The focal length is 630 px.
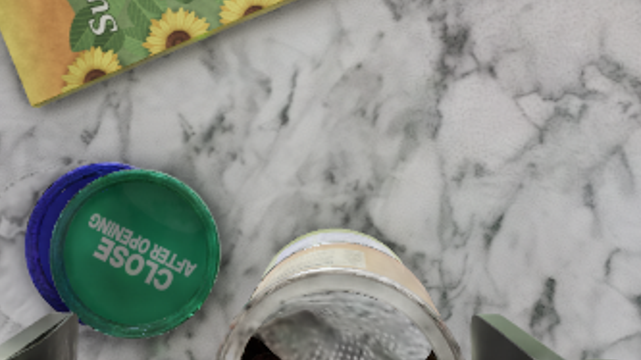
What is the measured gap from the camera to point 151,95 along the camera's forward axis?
33.2 centimetres

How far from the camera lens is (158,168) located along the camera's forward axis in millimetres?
334

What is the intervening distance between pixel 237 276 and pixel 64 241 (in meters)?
0.09

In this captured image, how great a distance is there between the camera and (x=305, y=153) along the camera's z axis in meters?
0.33

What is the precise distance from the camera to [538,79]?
334 mm

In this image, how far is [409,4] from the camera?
33.2 centimetres

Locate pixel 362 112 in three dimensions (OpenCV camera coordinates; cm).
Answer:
(2.1, -3.6, 33.4)

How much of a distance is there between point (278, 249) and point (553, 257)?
0.14m

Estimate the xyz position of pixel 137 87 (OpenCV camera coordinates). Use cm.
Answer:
(-10.0, -5.0, 33.2)

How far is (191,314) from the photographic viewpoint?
1.067 ft

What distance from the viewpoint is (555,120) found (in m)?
0.34

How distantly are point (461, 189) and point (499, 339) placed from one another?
8.47 inches

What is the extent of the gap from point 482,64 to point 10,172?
0.26 meters

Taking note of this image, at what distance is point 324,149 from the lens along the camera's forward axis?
13.16 inches
